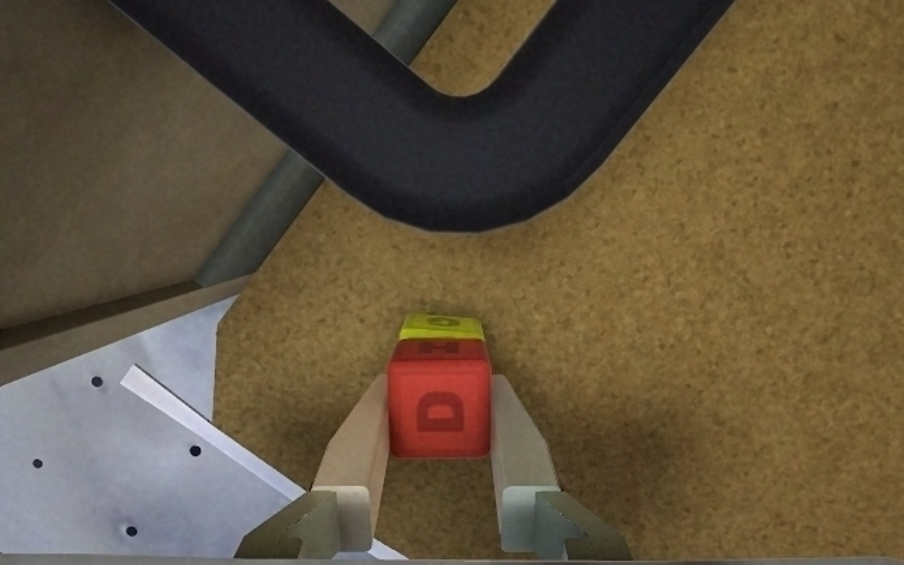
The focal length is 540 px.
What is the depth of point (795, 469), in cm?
25.5
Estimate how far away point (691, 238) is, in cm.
24.0
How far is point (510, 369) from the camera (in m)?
0.249
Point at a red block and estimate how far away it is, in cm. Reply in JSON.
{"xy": [432, 399], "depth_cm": 17.5}
